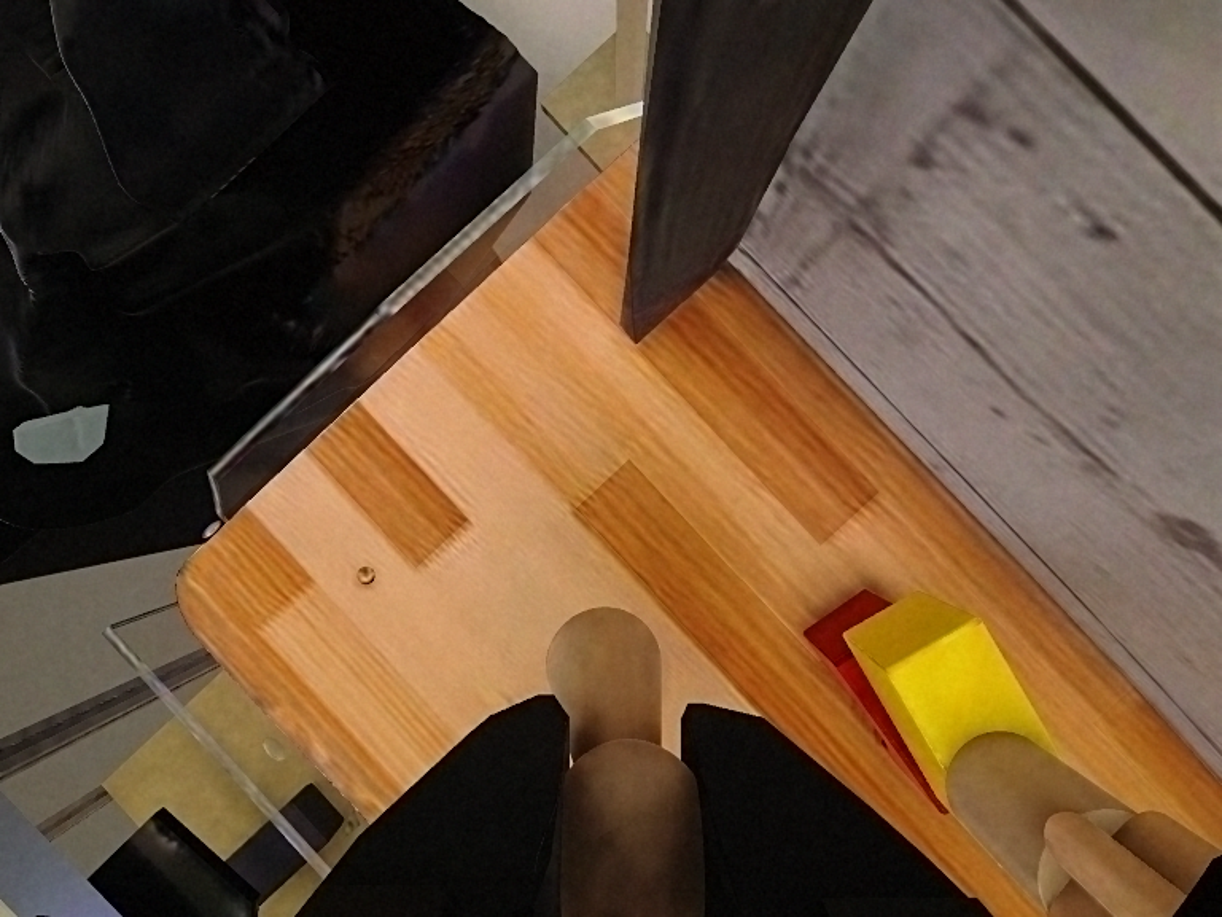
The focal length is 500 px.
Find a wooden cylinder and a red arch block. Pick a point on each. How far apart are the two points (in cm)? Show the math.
Wooden cylinder: pixel (998, 777), depth ≈ 11.7 cm
Red arch block: pixel (825, 643), depth ≈ 17.1 cm
Difference across the image ≈ 2.0 cm
Depth difference = 17.1 - 11.7 = 5.4 cm
Total distance = sqrt(difference across the image^2 + depth difference^2) = sqrt(2.0^2 + 5.4^2) = 5.8 cm
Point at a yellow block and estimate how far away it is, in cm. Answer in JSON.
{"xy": [923, 691], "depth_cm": 13.0}
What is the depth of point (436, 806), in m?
0.046
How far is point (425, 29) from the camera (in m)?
0.292
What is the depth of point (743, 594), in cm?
18.9
